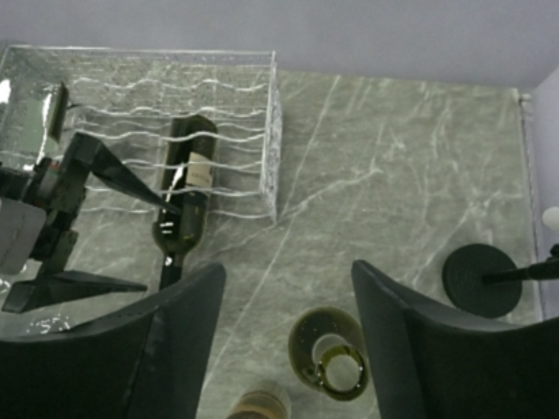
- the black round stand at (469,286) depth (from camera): 41.4 cm.
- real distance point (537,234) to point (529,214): 4.0 cm.
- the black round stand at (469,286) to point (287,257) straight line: 27.9 cm.
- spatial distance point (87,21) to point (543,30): 76.1 cm.
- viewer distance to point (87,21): 58.2 cm.
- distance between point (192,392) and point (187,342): 2.1 cm.
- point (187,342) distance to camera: 10.4 cm.
